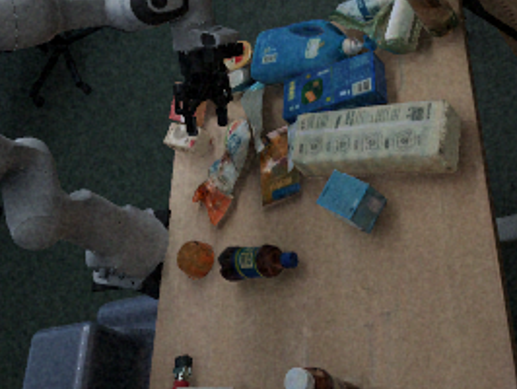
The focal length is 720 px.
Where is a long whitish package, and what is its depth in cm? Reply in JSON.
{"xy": [418, 131], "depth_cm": 123.4}
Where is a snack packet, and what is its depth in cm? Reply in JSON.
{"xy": [275, 185], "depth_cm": 144.8}
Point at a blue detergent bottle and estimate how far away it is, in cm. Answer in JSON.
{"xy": [271, 57], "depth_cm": 155.3}
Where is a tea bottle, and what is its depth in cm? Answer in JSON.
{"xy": [428, 12], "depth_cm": 132.4}
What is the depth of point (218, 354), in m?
1.36
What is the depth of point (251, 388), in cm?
128.1
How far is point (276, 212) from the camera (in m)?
1.43
